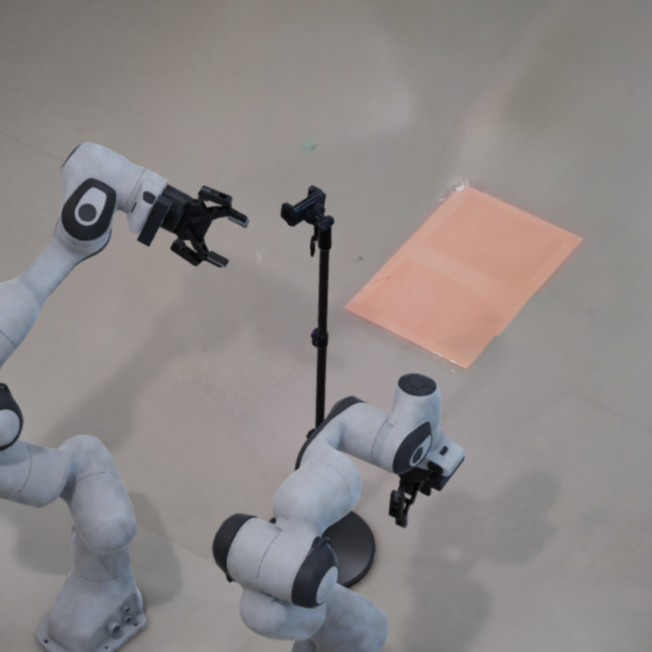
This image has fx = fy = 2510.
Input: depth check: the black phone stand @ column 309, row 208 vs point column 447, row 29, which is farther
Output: As for the black phone stand @ column 309, row 208 and point column 447, row 29, the farther away is point column 447, row 29.
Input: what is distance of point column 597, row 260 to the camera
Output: Relative to the camera, point column 597, row 260 sits at a depth of 5.57 m.
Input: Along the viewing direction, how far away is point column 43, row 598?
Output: In this image, the depth of point column 43, row 598 is roughly 4.89 m.
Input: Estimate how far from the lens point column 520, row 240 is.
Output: Relative to the camera, point column 520, row 240 sits at a depth of 5.61 m.
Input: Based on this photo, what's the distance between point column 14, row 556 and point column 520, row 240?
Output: The Euclidean distance from point column 14, row 556 to point column 520, row 240 measures 1.40 m.
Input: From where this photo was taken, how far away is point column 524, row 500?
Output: Looking through the camera, point column 524, row 500 is about 5.08 m away.
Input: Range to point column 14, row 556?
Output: Point column 14, row 556 sits 4.97 m from the camera.
